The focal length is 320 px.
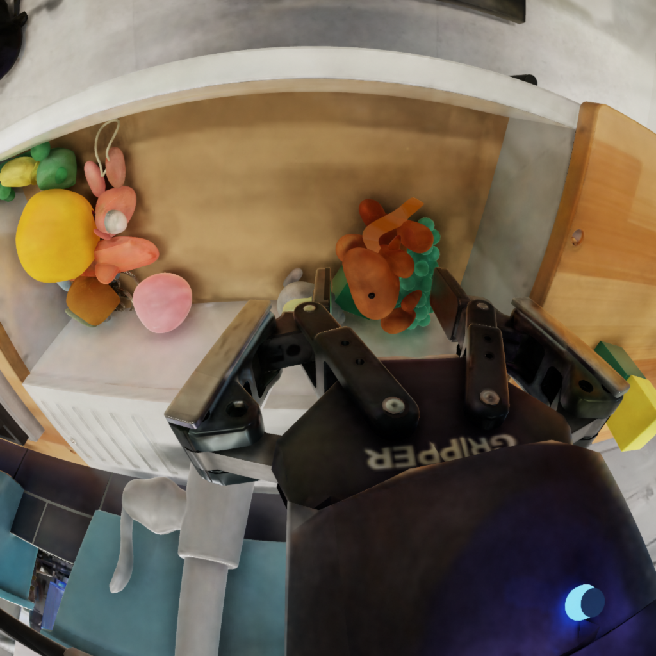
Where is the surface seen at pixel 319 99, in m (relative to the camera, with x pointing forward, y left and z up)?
(0.141, 0.005, 0.119)

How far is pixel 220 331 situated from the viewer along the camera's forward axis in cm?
21.8

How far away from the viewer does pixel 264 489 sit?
23.2cm

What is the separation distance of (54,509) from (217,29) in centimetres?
77.2

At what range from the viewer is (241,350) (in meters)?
0.094

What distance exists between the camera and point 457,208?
0.618ft

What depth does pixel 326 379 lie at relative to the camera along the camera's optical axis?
0.102 metres

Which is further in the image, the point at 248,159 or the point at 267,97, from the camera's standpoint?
the point at 248,159

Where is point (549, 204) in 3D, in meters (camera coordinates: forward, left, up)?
(0.115, -0.100, 0.056)

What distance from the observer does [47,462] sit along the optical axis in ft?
0.732

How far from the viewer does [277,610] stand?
0.448 ft

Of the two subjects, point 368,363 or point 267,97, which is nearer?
point 368,363

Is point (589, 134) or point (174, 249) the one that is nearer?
point (589, 134)

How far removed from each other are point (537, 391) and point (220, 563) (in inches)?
6.73

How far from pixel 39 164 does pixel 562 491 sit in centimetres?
25.9

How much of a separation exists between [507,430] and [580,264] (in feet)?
0.313

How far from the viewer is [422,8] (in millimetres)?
384
